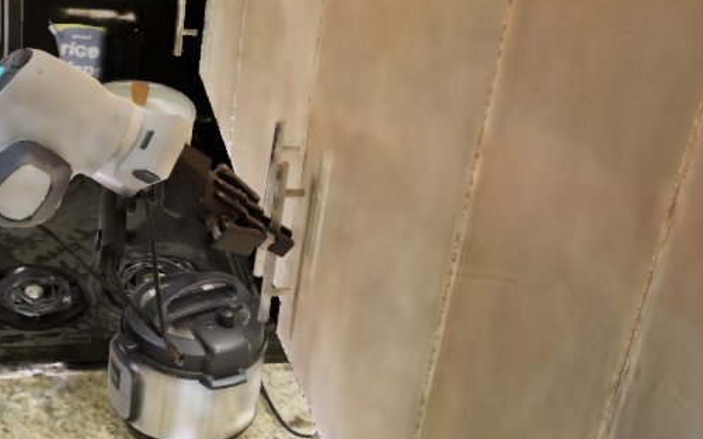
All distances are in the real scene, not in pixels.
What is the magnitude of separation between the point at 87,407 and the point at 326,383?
99.8cm

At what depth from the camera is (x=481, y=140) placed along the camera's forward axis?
1.07m

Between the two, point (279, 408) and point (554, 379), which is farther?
point (279, 408)

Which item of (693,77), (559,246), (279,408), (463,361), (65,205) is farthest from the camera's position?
(65,205)

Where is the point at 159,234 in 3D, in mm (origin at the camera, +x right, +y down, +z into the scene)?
(-374, 30, 2745)

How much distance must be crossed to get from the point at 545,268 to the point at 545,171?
6.6cm

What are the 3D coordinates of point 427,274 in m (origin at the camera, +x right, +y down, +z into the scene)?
(0.064, 0.046, 1.194)

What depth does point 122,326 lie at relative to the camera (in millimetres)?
2267

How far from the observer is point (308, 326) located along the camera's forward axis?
1.53m

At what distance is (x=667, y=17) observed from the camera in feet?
2.64

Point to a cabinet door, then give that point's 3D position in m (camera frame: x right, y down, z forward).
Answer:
(392,0), at (0.036, -0.193, 1.247)

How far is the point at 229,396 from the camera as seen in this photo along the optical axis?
2242 millimetres

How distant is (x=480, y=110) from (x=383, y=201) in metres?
0.23

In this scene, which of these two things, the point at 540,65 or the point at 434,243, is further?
the point at 434,243

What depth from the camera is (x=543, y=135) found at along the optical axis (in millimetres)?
967

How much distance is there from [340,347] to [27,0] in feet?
5.97

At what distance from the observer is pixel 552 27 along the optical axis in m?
0.95

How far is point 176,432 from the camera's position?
225.3 centimetres
